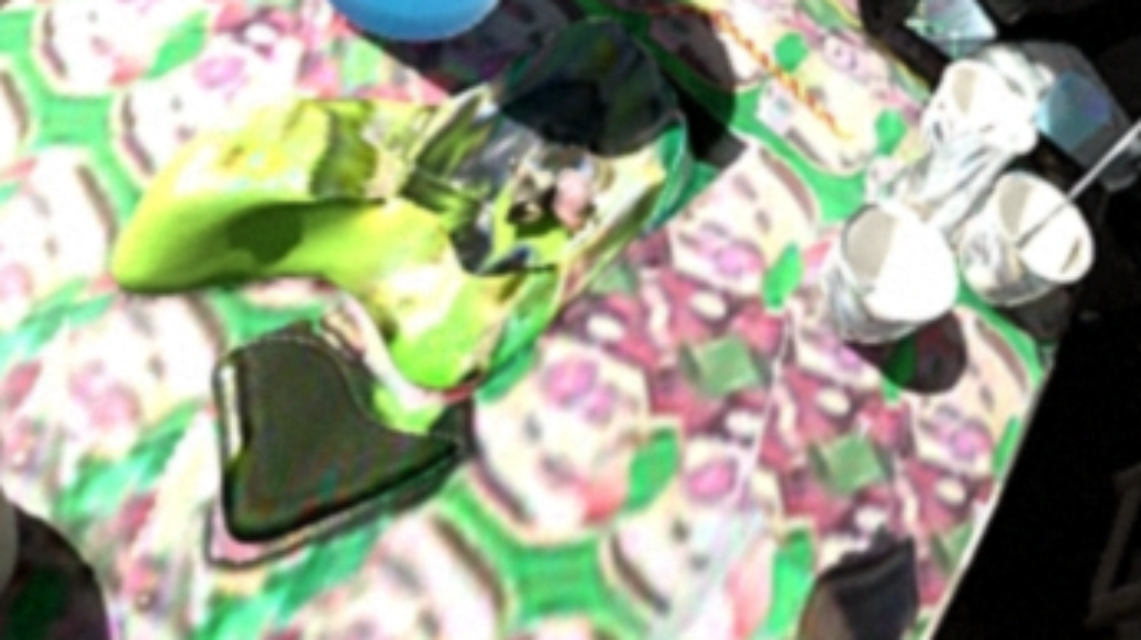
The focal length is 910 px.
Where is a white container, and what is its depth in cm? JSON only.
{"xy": [915, 268], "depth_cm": 46.9}
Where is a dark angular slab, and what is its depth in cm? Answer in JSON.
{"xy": [281, 456], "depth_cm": 33.6}
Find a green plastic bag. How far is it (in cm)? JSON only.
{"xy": [473, 186], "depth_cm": 43.4}
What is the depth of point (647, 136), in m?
0.47
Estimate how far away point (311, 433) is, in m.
0.35
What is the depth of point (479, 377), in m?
0.39
